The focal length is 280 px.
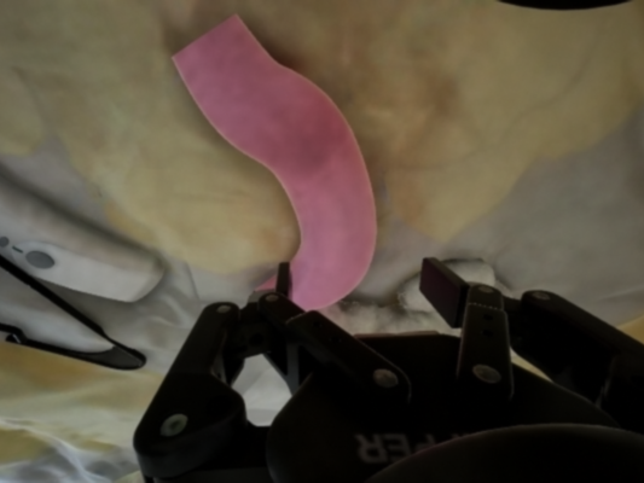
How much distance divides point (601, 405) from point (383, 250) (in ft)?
0.536

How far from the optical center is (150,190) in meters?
0.180

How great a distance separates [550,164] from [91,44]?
269 millimetres

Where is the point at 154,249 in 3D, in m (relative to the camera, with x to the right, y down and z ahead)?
(-0.137, 0.006, 0.221)

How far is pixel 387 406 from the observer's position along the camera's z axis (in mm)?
66

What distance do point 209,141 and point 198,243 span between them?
0.087 meters

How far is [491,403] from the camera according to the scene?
69mm

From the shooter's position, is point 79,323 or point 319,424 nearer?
point 319,424

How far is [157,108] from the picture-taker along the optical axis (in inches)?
5.95

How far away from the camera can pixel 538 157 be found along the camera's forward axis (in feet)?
0.603

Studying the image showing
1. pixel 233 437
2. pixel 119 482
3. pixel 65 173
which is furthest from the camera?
pixel 119 482

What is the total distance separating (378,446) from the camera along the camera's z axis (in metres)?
0.061

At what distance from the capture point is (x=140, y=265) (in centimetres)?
21.6

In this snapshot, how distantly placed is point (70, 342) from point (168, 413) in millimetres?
282

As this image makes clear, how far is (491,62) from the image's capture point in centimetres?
14.8

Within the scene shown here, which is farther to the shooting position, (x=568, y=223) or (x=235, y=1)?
(x=568, y=223)

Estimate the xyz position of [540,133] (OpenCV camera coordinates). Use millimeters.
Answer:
(127, -63, 173)
